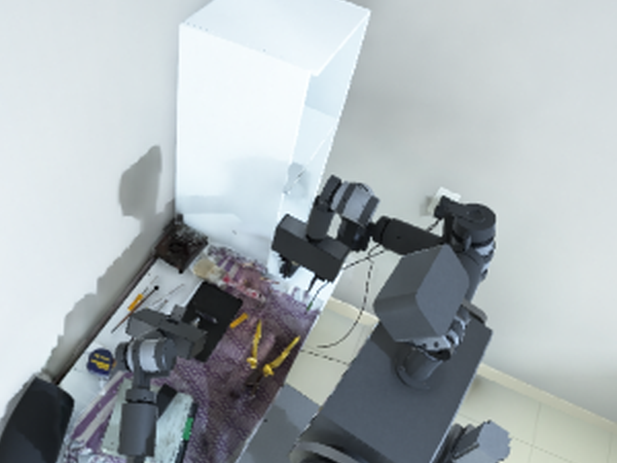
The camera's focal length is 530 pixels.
Query: What's the camera depth reading for the black speaker at (23, 439)?
Result: Around 888 millimetres.
Query: Is the distance from the camera to the purple woven cloth at (219, 406) greater than the distance to the point at (165, 7)?
Result: Yes.
Query: Estimate the distance from the camera to the point at (441, 420).
Result: Around 712 millimetres.
